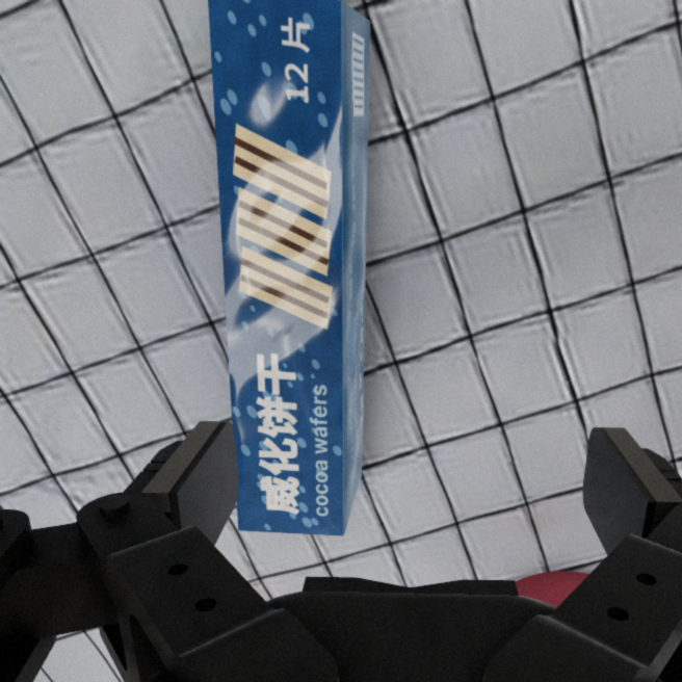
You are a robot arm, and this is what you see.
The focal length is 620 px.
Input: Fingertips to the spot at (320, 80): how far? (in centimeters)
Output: 13.8 cm
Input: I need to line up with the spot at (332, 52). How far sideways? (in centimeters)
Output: 2.7 cm left
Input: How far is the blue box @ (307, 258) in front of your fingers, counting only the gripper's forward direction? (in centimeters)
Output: 9.5 cm
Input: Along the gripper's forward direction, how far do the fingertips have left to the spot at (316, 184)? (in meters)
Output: 0.096 m
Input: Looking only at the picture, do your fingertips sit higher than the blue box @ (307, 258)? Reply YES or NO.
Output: NO
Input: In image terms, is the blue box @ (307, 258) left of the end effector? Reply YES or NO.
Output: YES
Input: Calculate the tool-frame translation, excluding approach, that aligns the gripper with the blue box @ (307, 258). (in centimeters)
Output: 3.9 cm left and 3.4 cm up
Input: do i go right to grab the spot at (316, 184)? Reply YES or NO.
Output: NO
